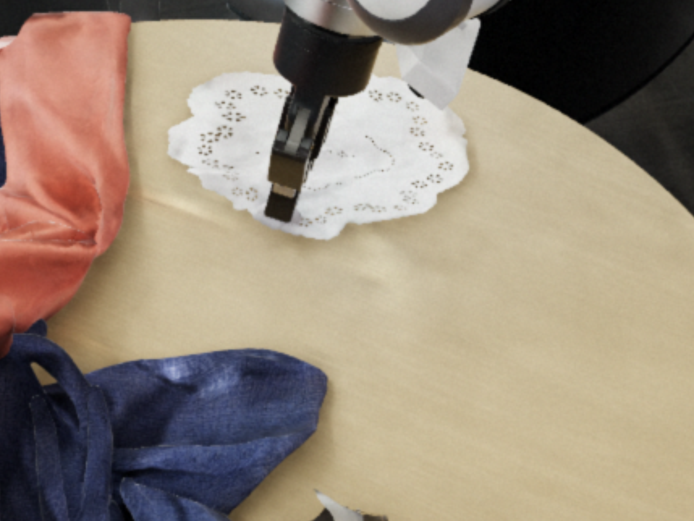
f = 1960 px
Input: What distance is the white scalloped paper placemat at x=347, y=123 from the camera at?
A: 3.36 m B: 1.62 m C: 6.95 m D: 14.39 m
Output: B
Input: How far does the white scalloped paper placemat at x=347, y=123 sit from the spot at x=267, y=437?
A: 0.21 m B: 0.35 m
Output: B
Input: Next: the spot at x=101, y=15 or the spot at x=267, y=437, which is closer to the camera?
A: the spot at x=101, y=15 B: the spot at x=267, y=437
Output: B
